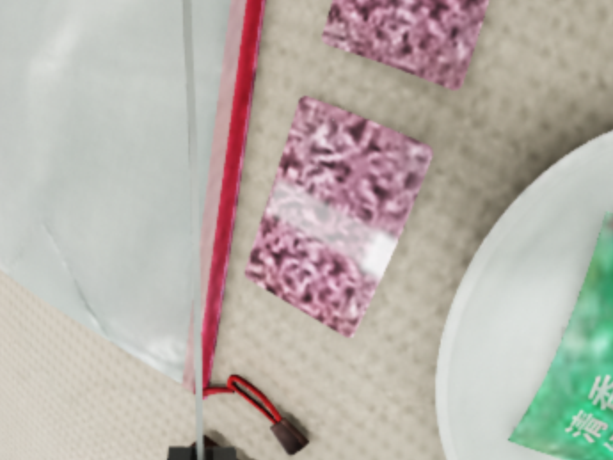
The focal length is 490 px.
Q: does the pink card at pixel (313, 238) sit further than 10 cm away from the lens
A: Yes
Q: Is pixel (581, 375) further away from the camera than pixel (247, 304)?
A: No
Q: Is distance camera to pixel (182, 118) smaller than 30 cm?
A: Yes
